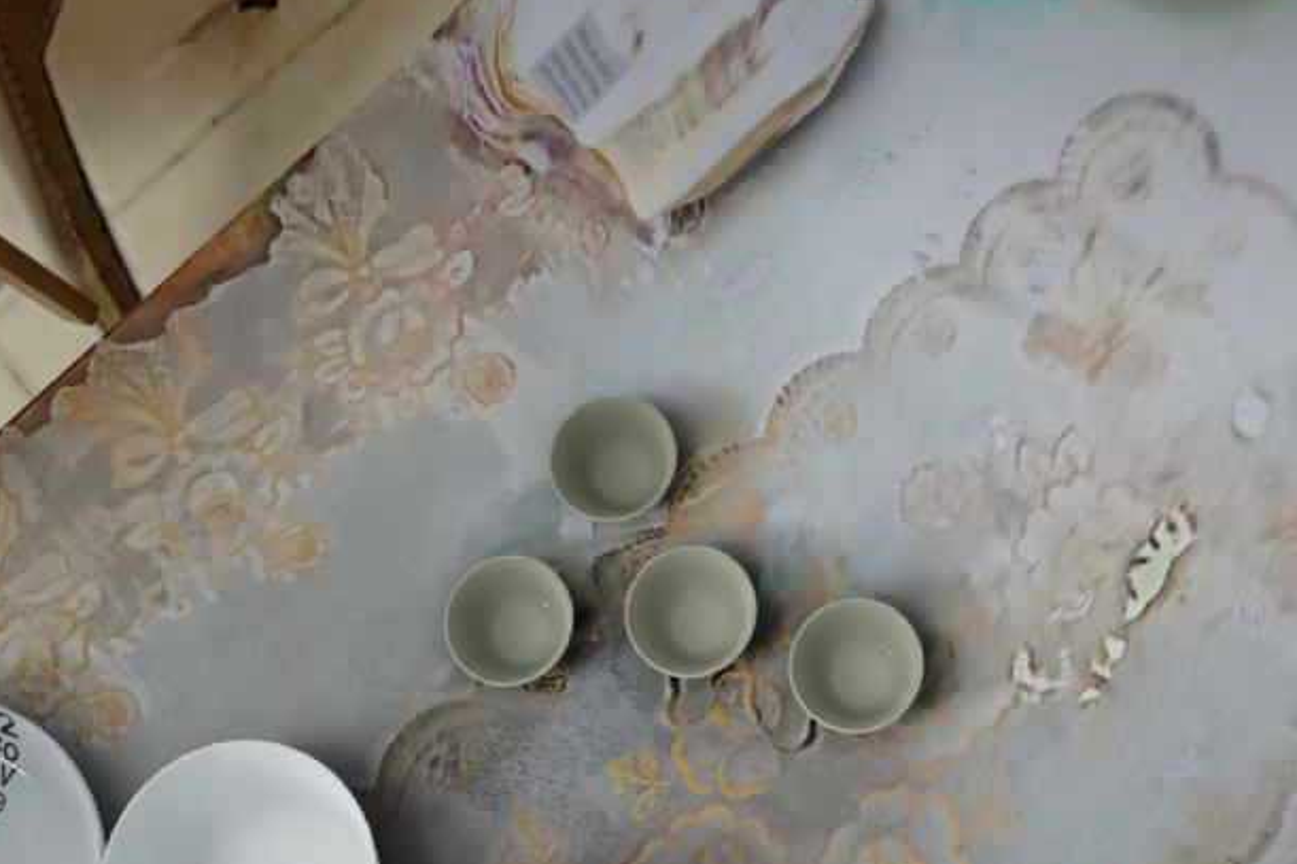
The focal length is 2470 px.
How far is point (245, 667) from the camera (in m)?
1.200
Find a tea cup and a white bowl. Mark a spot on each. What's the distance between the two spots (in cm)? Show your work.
Tea cup: pixel (828, 667), depth ≈ 114.9 cm
White bowl: pixel (217, 854), depth ≈ 116.8 cm
Offset across the image ≈ 30.3 cm
Depth offset = 116.8 − 114.9 = 1.9 cm
Distance = √(offset across the image² + depth offset²) = √(30.3² + 1.9²) = 30.4 cm
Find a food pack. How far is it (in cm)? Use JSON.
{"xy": [629, 47], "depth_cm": 120.4}
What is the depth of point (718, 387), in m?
1.198
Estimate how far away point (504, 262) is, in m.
1.232
